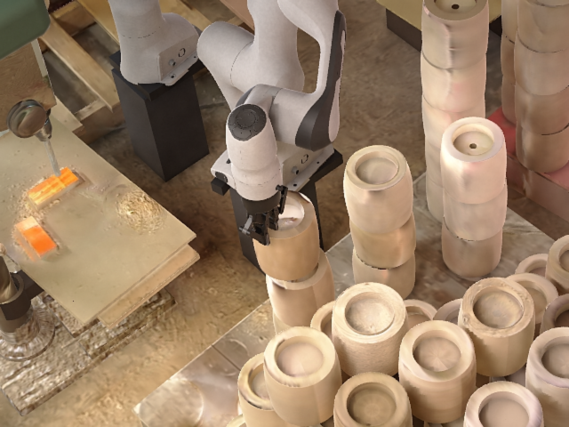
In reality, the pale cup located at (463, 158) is 0.13 m wide.
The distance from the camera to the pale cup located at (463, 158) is 2.86 m.
